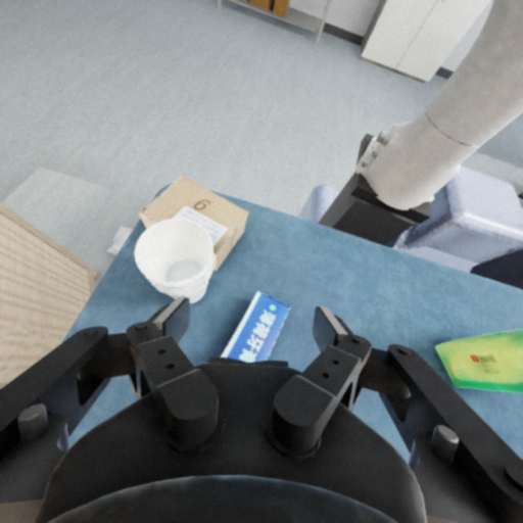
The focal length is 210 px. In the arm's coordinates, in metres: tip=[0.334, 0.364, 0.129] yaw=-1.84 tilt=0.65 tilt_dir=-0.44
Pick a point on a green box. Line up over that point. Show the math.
Green box: pixel (482, 372)
Spot straight below the gripper: (237, 331)
Offset right in the picture ≈ 0.338 m
Offset up in the picture ≈ -0.030 m
Picture right, in the arm's axes = (cos(yaw), sin(yaw)) = (cos(-1.84), sin(-1.84)) = (-0.266, -0.964)
Picture up, in the arm's axes = (-sin(yaw), cos(yaw)) = (0.964, -0.266)
Move = offset right * picture right + offset up * picture up = 0.338 * (-0.266, -0.964) + (-0.030) * (0.964, -0.266) = (-0.119, -0.318) m
Target = tip + move = (0.334, 0.364) + (-0.119, -0.318) = (0.215, 0.046) m
Length of the move = sqrt((-0.119)^2 + (-0.318)^2) = 0.340 m
Lined up to begin with (within 0.02 m)? 0.340 >= 0.02, so no
